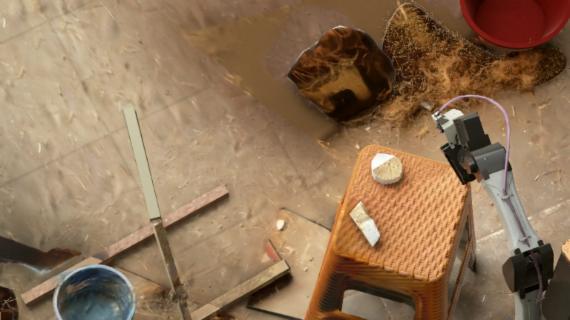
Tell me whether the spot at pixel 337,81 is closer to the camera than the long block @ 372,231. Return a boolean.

False

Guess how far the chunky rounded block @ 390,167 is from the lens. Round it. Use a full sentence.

The camera sees the chunky rounded block @ 390,167 at a depth of 3.8m.

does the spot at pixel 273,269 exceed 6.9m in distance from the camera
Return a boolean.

False

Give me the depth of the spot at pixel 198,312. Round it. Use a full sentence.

The spot at pixel 198,312 lies at roughly 4.3m from the camera.

